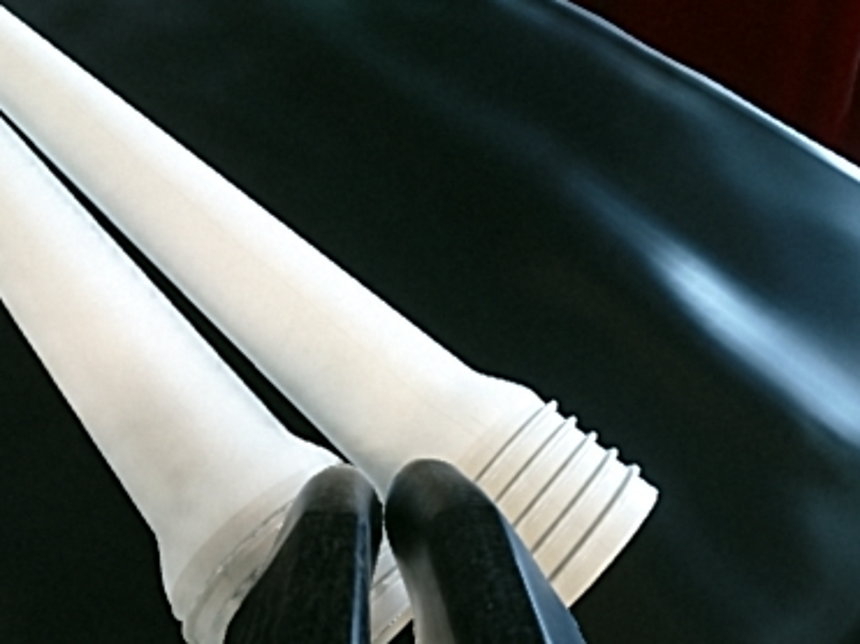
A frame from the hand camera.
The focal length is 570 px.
Question: Which direction along each gripper axis, and how far, to get the fingertips on the spot at pixel (817, 487) (mm)? Return JSON. Use signs: + is right and up and forward.
Answer: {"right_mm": 141, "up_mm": -40, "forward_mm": 52}

Question: Which direction along each gripper axis, and how far, to get the fingertips on the white table leg at (144, 360) (mm)? Return JSON. Use signs: + is right and up and forward.
Answer: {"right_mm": -54, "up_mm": 11, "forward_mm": 40}

Question: Which direction along each gripper axis, and how far, to get the fingertips on the spot at pixel (717, 269) (mm)? Return JSON. Use signs: + is right and up and forward.
Answer: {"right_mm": 140, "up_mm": 13, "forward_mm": 123}

